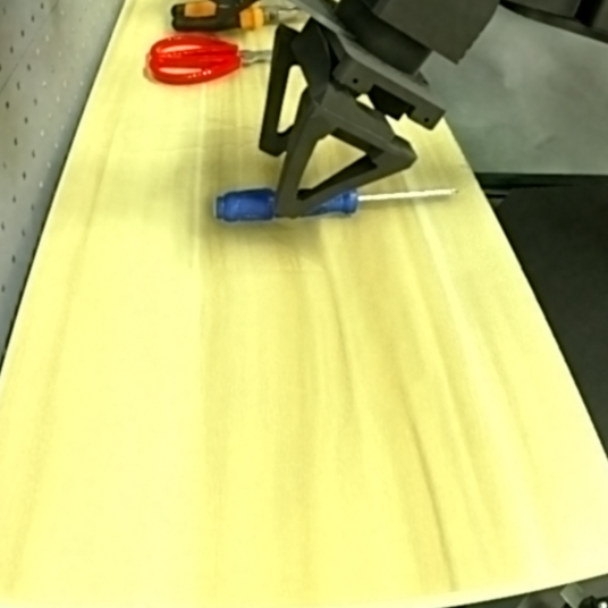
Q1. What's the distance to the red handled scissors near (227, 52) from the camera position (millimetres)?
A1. Roughly 559 mm from the viewpoint.

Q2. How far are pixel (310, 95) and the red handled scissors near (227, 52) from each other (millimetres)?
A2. 293 mm or so.

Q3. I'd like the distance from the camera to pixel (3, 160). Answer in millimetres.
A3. It's 333 mm away.

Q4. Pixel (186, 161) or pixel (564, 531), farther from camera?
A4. Farther: pixel (186, 161)

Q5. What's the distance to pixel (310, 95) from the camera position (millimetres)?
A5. Roughly 303 mm.

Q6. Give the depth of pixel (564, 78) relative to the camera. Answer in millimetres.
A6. The depth is 1982 mm.

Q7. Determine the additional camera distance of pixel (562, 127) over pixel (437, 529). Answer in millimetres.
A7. 1487 mm farther.

